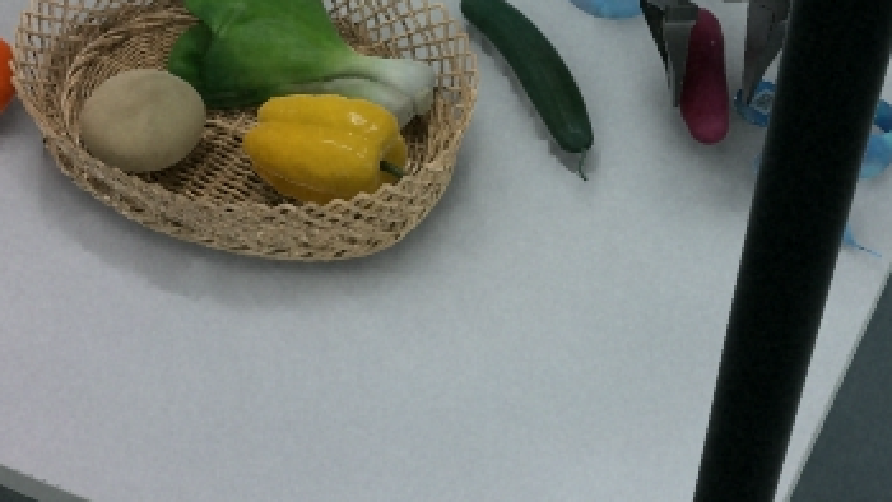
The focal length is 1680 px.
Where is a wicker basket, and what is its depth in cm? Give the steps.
Pixel: (197, 192)
Edge pixels: (15, 34), (458, 145)
Apparent size = sqrt((458 - 15)^2 + (145 - 34)^2) = 457 px
True size: about 29.8 cm
Distance = focal length * true size / apparent size = 1680 * 29.8 / 457 = 109.5 cm
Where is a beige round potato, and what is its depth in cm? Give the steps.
Pixel: (121, 121)
Edge pixels: (92, 96), (193, 147)
Apparent size = sqrt((193 - 92)^2 + (147 - 96)^2) = 113 px
True size: about 7.2 cm
Distance = focal length * true size / apparent size = 1680 * 7.2 / 113 = 107.0 cm
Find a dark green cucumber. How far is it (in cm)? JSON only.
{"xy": [533, 59], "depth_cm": 112.9}
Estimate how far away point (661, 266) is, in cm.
105.0
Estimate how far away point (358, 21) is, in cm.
115.2
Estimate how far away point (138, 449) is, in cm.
94.5
